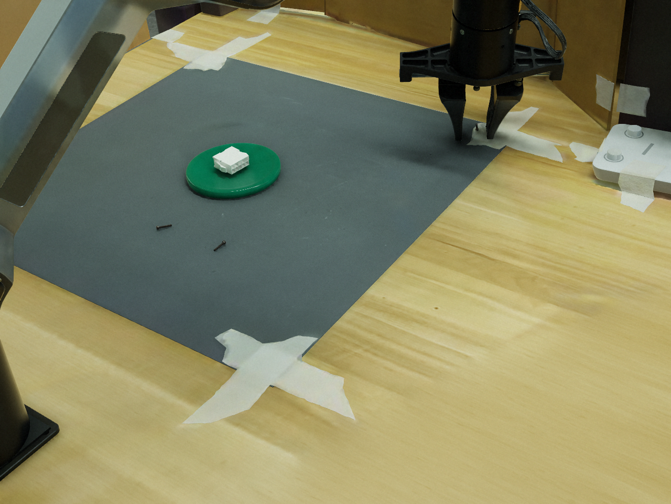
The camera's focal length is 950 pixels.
Is it more than 400mm from the camera to the white terminal at [235, 158]? Write 1 for yes and 0 for no.
Answer:
1
Checking: how far is pixel [120, 357] from my camera right now? Report lengths in mm.
Answer:
Pixel [120, 357] lies at roughly 692mm from the camera.
How far apart are pixel [235, 230] and the white terminal at [235, 158] in real space, point to point? Report lengths in mm.
Answer:
distance from pixel [235, 230] to the white terminal at [235, 158] is roughly 92mm
Is the separation between pixel [587, 23] and the camera under 400mm? Write 1 for yes and 0 for no.
Answer:
0
Report the depth value at pixel [235, 230]. Report lengths in mm.
Answer:
Pixel [235, 230] appears at a camera distance of 811mm.
What is the distance between the camera and pixel [339, 275]? Report lengths in mm.
Answer:
The range from the camera to pixel [339, 275] is 752mm.
How far away from the viewer does pixel [335, 324] sit? Report lengths in mm.
Answer:
The camera is separated from pixel [335, 324] by 707mm.
From this vantage point, how far off is pixel [442, 166]? Report lengths in mm.
Answer:
From the look of it, pixel [442, 166] is 874mm from the camera.
